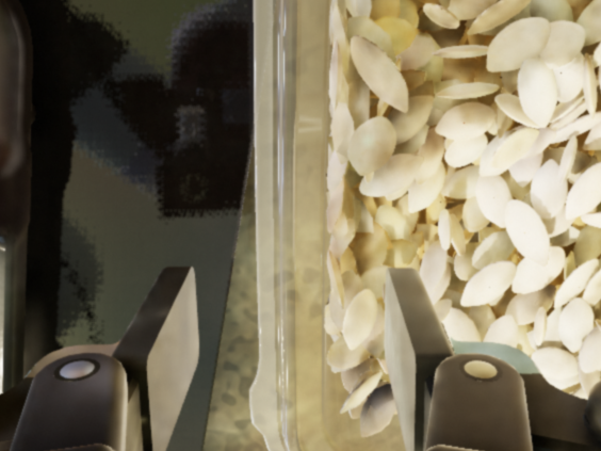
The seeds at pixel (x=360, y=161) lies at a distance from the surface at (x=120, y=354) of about 8 centimeters.
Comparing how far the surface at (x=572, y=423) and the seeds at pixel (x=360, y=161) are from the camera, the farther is the seeds at pixel (x=360, y=161).
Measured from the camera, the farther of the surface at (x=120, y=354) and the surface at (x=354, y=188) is the surface at (x=354, y=188).
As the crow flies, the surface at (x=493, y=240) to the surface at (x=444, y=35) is 6 centimeters.
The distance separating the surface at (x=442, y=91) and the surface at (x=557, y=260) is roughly 6 centimeters.
